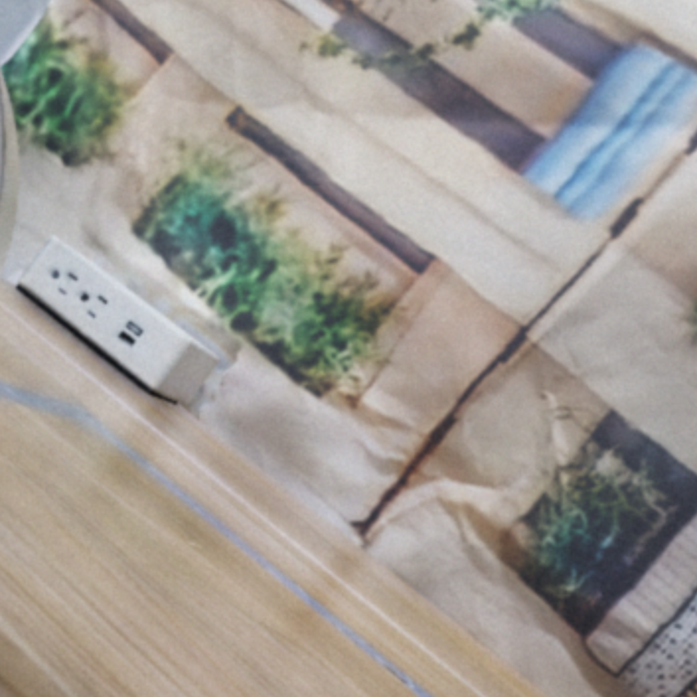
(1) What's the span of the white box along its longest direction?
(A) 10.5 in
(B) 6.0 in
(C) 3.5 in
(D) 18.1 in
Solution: (B) 6.0 in
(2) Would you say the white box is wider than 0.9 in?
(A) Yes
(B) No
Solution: (A) Yes
